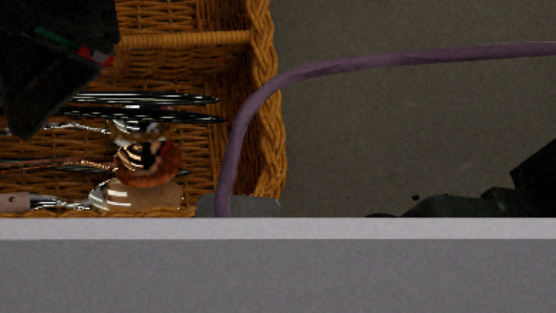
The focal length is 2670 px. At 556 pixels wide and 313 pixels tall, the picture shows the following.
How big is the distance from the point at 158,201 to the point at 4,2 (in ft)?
0.677

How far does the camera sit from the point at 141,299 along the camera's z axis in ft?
1.968

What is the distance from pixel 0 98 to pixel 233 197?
28.1 cm

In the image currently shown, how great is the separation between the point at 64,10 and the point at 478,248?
2.922ft

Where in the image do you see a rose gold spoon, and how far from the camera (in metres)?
(158, 170), 1.596 metres

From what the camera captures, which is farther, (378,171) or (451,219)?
(378,171)

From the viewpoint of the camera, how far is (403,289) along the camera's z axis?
60.4 centimetres

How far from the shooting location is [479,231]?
22.96 inches

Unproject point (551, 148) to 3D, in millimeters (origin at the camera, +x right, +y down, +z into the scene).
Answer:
(125, -4, 1226)

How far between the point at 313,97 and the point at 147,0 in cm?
12.1

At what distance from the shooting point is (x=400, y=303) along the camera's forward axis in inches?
24.08

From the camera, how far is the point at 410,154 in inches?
64.79

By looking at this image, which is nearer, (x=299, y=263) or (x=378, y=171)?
(x=299, y=263)

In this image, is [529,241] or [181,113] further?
[181,113]

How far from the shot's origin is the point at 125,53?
160.5 cm

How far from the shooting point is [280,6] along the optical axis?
5.518 ft

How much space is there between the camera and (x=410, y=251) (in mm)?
586

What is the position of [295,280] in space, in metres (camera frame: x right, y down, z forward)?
(0.004, 0.028, 0.596)
